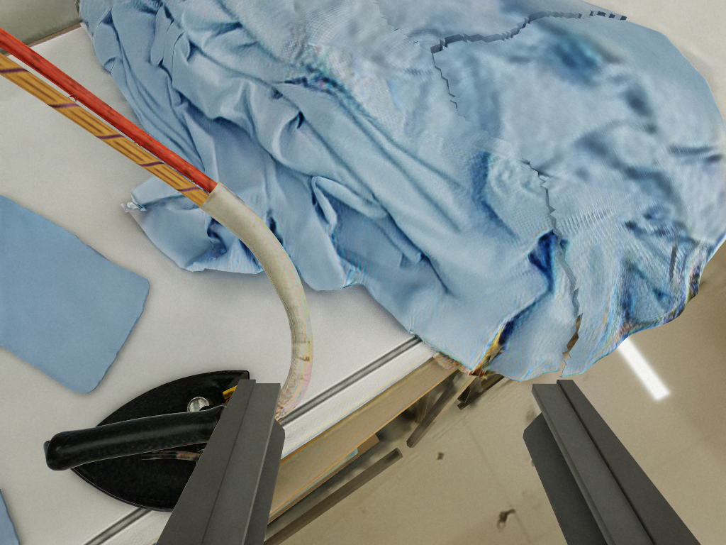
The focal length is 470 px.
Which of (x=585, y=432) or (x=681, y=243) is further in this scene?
(x=681, y=243)

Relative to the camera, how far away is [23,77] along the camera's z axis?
1.129ft

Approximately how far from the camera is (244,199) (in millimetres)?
552

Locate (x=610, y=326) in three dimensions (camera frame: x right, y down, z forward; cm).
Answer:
(32.8, 7.1, 62.7)

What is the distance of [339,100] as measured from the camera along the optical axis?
0.541 m

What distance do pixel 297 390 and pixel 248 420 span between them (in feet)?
1.073

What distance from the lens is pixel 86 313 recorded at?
0.572 metres

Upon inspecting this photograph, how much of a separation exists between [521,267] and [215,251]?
372mm

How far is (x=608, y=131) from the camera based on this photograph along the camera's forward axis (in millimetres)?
562

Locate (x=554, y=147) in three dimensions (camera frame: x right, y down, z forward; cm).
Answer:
(21.0, -13.7, 51.8)

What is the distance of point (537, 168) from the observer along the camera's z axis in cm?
50.4

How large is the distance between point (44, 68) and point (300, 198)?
267mm

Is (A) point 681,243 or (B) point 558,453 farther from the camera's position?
(A) point 681,243

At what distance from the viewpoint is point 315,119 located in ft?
1.800

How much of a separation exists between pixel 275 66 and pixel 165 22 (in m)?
0.193

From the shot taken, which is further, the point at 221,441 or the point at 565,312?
the point at 565,312

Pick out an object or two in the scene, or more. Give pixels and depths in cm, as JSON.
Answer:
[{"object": "light blue cloth", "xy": [83, 313], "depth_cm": 57.2}, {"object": "hose", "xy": [294, 391], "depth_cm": 44.3}]

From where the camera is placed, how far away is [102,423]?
0.515 meters
